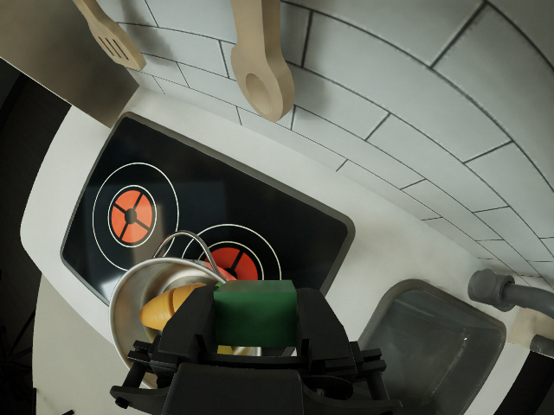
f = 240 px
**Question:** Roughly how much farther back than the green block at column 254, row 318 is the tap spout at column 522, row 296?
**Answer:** ~26 millimeters

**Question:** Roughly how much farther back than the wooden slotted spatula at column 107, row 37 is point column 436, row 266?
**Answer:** ~104 millimeters

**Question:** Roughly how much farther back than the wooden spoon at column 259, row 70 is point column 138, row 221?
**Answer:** ~116 millimeters

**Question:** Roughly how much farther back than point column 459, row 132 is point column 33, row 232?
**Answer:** ~118 millimeters

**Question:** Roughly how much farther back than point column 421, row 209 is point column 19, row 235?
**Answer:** ~557 millimeters

